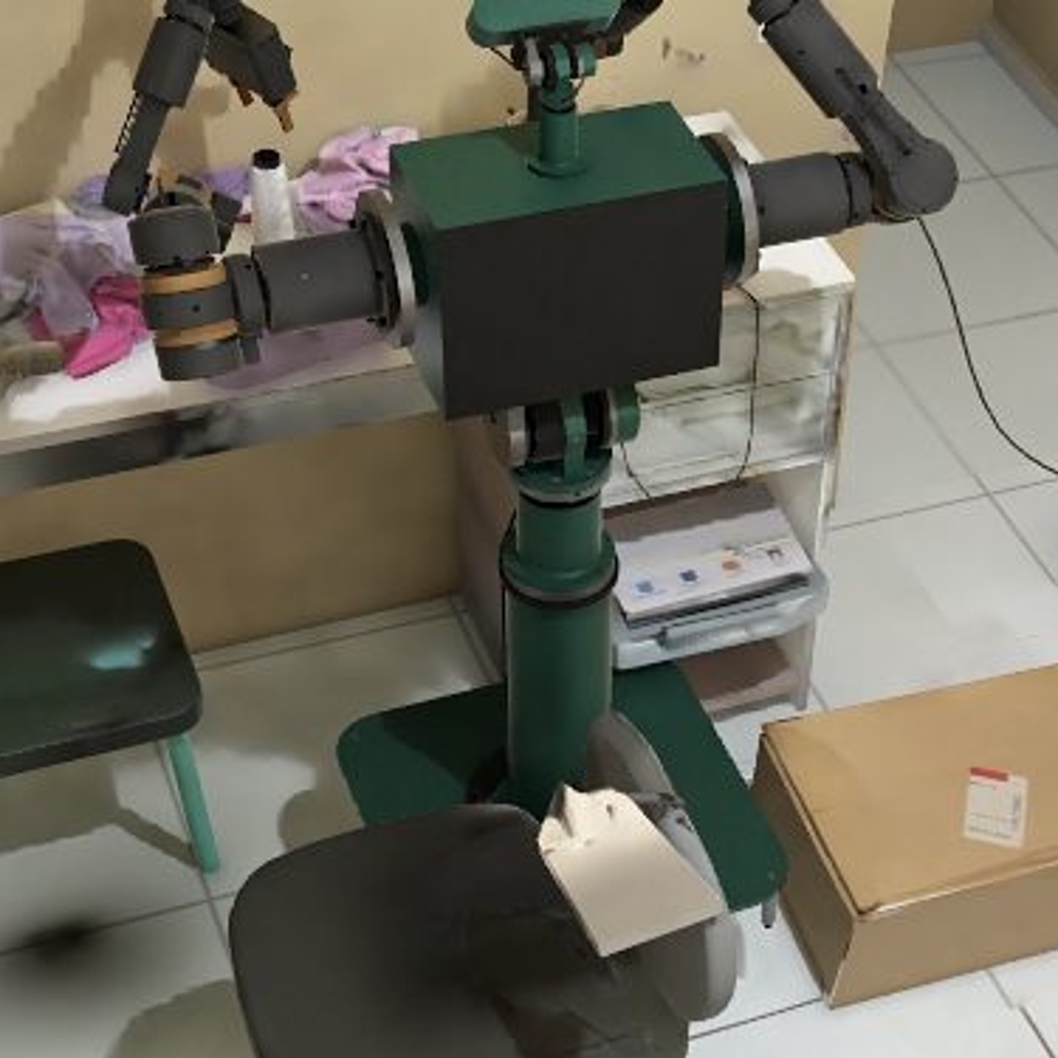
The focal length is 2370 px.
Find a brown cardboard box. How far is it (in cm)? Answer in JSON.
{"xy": [1036, 828], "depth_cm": 328.3}
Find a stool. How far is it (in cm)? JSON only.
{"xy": [35, 650], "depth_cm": 313.2}
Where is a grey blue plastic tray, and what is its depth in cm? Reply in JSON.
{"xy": [712, 633], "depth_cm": 334.4}
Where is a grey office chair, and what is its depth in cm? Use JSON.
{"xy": [529, 1000], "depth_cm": 270.9}
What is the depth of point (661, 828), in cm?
259.6
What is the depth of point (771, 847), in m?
3.138
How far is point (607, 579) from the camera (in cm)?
284.8
